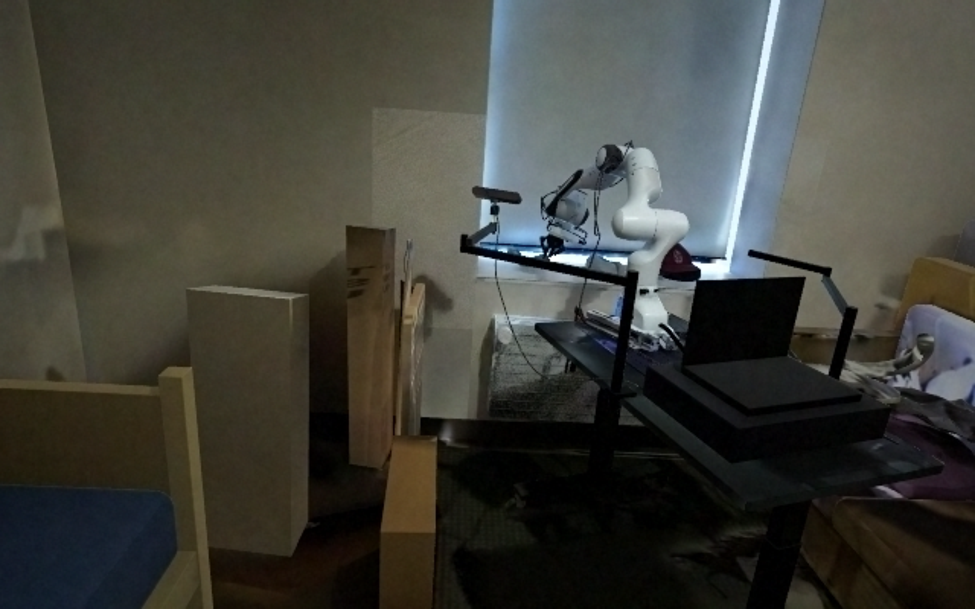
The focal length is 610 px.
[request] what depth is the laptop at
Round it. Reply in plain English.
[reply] Seen from the camera, the laptop lies at a depth of 5 feet.
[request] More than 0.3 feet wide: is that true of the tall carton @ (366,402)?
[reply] Yes.
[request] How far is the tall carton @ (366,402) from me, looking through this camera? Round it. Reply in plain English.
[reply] The range from the camera to the tall carton @ (366,402) is 8 feet.
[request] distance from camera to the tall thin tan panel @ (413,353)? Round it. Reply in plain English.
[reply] The distance between the lens and the tall thin tan panel @ (413,353) is 7 feet.
